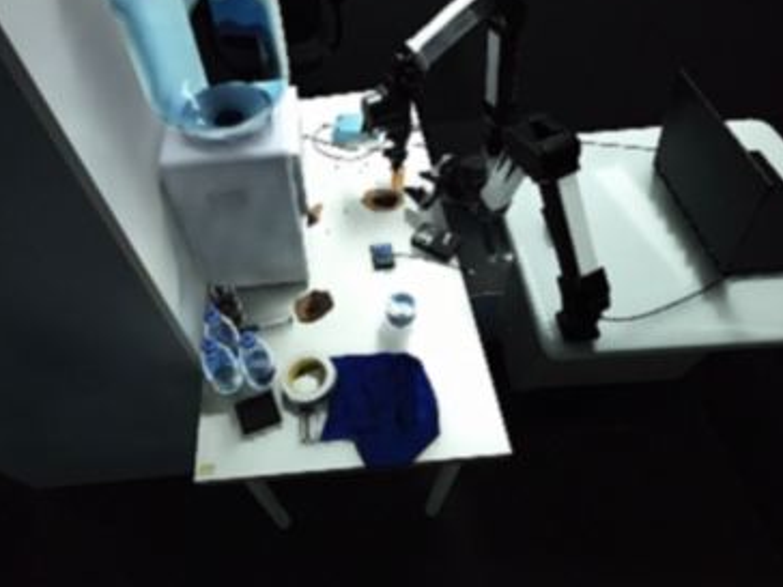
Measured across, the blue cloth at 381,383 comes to 21.9 centimetres.
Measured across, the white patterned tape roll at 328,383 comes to 11.1 centimetres.
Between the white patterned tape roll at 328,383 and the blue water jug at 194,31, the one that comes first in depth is the blue water jug.
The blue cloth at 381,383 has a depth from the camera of 101.5 centimetres.
